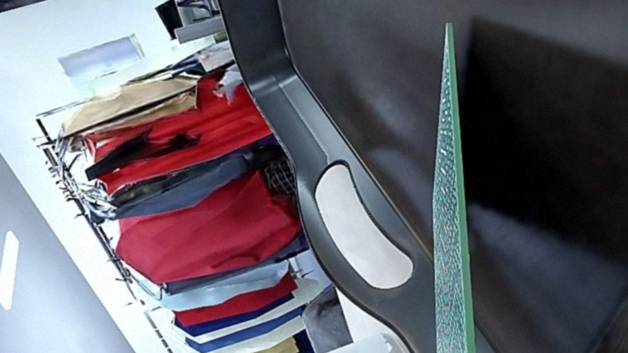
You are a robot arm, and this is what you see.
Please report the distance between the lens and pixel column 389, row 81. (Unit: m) Roughly 0.219 m.
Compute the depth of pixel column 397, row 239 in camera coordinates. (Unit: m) 0.268 m.
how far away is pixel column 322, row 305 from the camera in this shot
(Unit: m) The camera is 1.280 m from pixel column 322, row 305.
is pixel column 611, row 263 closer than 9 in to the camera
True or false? True
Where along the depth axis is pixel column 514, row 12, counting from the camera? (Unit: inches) It's 5.1 in away.
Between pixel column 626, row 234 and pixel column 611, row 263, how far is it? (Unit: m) The distance is about 0.013 m.
